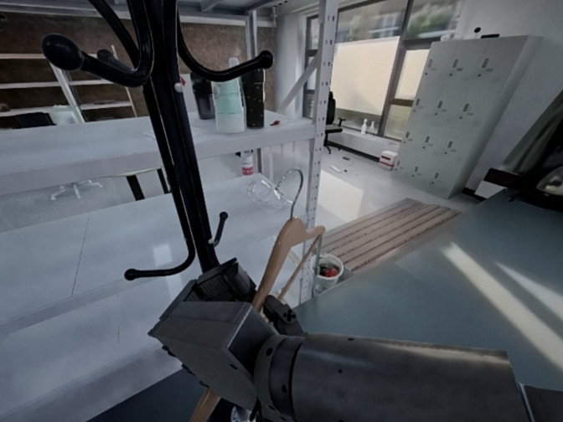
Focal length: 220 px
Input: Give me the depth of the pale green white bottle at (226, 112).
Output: 73.9 centimetres
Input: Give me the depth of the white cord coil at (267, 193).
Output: 123.2 centimetres
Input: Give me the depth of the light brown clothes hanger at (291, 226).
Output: 28.7 centimetres
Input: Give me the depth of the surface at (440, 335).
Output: 137.7 centimetres
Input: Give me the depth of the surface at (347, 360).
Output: 10.7 centimetres
